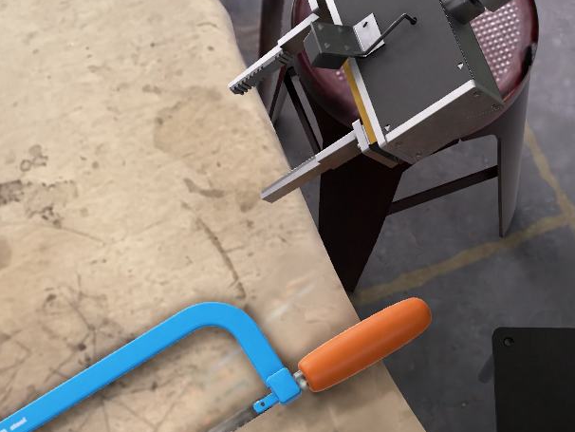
By my estimate, pixel (178, 38) is 37.4 inches from the camera.
For pixel (93, 68) versus the blue hacksaw @ (343, 354), the deeper object is pixel (93, 68).
Measured point to point, the blue hacksaw @ (343, 354) and pixel (553, 92) are 45.4 inches apart.
The segment joining pixel (93, 68) and pixel (177, 98) has a length of 3.1 inches.
Between pixel (116, 387) and pixel (560, 225), the more distant from the lens is pixel (560, 225).
The camera is separated from pixel (177, 98) by 36.6 inches.
In this image, the depth of pixel (135, 216) is roughly 35.1 inches.
From where the picture was taken, pixel (553, 92) is about 72.8 inches away.
